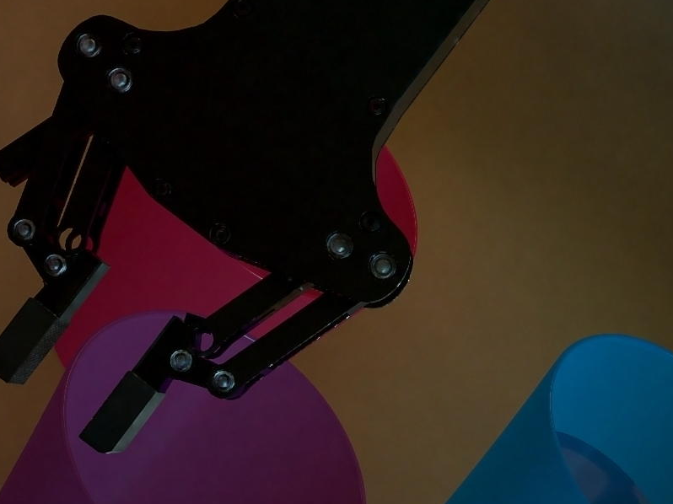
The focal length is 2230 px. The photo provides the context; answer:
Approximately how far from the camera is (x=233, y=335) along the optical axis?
0.483m

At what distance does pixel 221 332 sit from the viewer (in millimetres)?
481

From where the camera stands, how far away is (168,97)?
1.583 feet

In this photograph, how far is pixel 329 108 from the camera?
0.480 meters

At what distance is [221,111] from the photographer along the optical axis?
48.2 centimetres

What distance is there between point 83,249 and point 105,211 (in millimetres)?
18

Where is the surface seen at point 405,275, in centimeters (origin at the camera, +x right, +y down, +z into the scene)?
(1.5, 0.5, 47.9)

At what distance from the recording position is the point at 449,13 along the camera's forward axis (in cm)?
48.1

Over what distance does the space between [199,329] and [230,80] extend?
0.055 metres

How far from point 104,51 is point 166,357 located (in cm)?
6.8

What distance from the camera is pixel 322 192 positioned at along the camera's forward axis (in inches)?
18.86

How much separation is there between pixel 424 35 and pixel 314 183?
0.040 m

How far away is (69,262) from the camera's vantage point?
0.487 metres

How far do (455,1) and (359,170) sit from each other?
1.66 inches

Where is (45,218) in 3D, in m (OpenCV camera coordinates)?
(-0.066, -0.008, 0.501)

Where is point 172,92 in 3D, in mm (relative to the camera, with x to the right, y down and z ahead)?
(-36, -35, 483)

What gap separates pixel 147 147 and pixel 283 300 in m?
0.045

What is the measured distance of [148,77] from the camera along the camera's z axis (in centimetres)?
48.3
